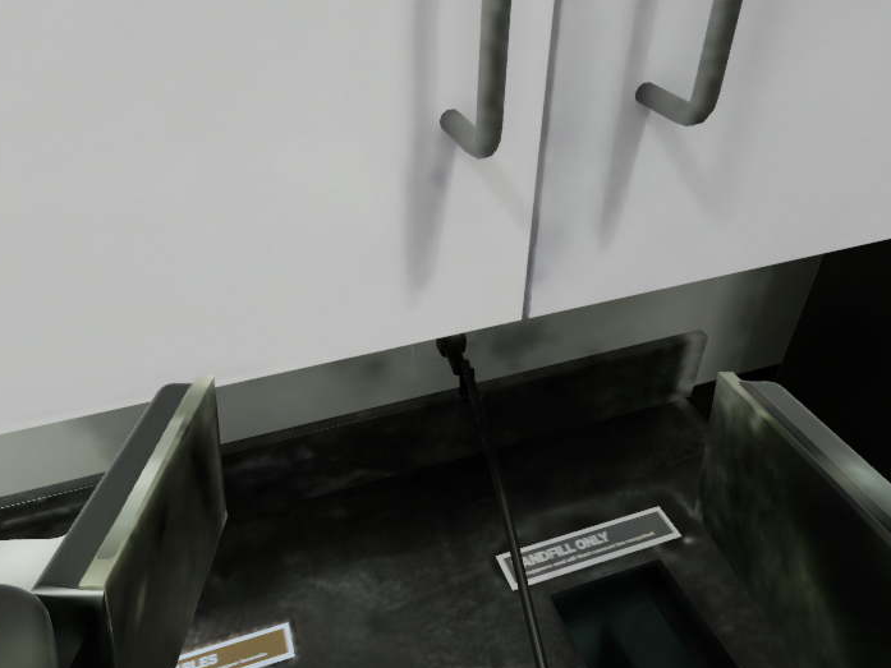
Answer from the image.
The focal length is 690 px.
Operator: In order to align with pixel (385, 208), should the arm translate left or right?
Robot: With the gripper as reference, pixel (385, 208) sits to the left.
